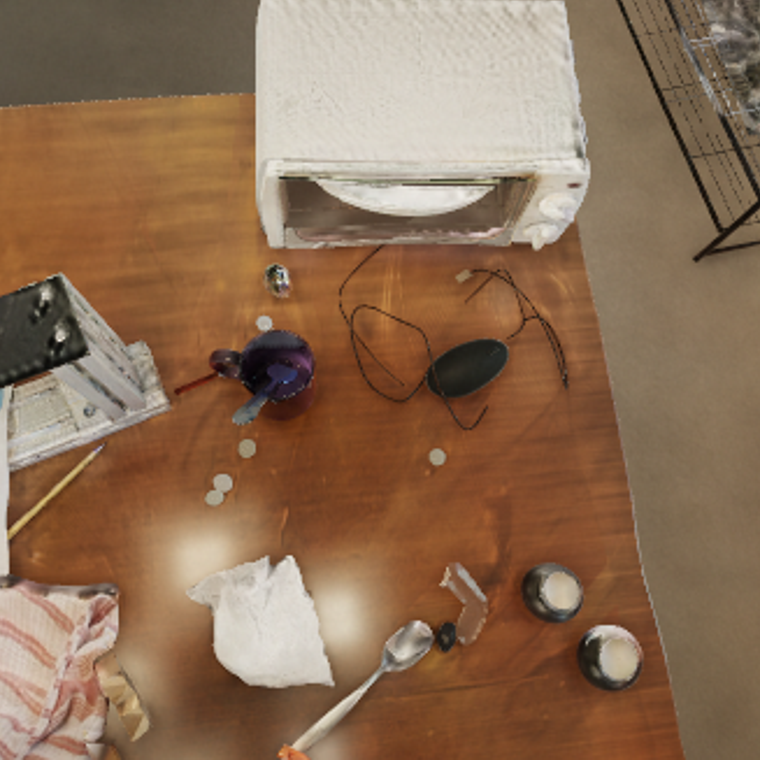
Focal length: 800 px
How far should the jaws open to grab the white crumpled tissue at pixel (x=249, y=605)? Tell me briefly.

Just about 11.0 cm.

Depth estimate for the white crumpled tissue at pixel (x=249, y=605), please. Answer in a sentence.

I'd estimate 85.5 cm.

